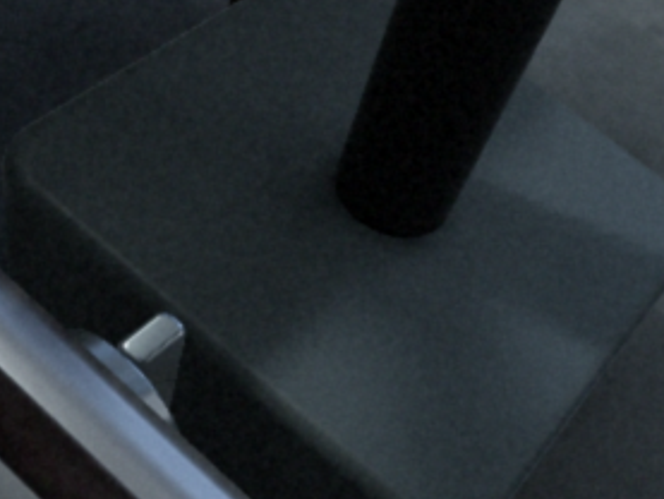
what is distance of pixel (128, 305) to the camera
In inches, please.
The depth is 37.7in.
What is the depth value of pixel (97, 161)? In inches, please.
I'd estimate 39.4in.
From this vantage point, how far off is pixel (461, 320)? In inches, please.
Approximately 38.9in.
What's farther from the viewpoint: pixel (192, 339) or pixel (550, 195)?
Pixel (550, 195) is the farther one.
